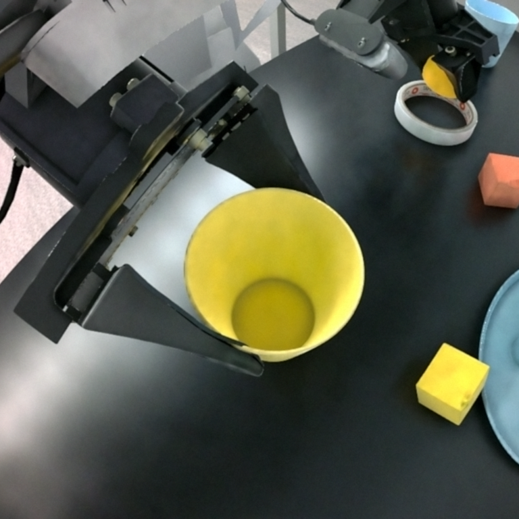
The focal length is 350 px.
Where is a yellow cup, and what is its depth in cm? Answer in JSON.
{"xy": [274, 268], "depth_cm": 21.6}
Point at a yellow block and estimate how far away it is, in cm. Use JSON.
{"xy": [457, 394], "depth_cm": 18.4}
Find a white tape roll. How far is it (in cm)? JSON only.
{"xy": [468, 109], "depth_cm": 33.4}
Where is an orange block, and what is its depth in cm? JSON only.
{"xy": [509, 174], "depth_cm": 26.8}
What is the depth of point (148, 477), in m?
0.195
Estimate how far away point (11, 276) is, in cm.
26.4
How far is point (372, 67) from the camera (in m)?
0.205
